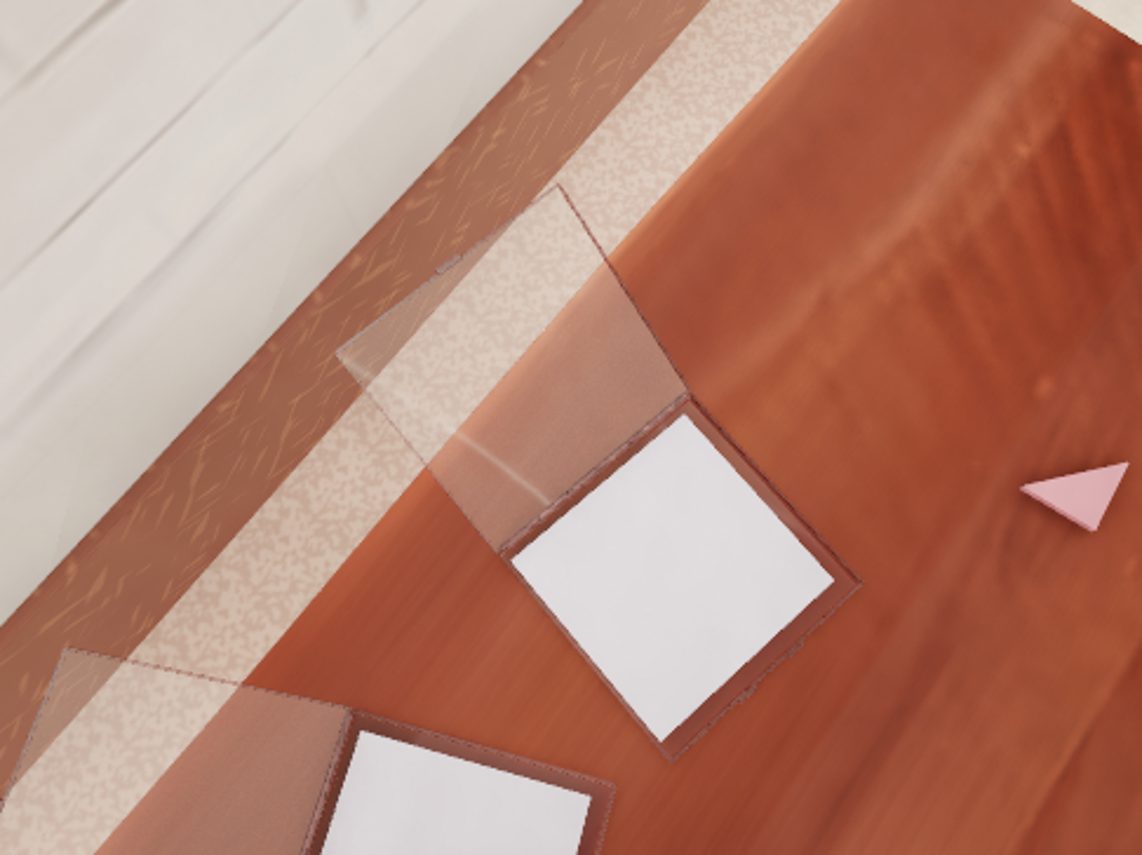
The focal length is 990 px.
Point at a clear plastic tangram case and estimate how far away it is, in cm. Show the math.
Location: (635, 550)
Edges: (442, 263), (771, 669)
Apparent span = √((771 - 442)² + (669 - 263)²) = 523 px
Actual span ≈ 22.4 cm
Depth = focal length × actual span / apparent span = 990 × 22.4 / 523 = 42.4 cm
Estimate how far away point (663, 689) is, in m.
0.424
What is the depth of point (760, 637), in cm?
43.1
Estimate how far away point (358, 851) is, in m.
0.401
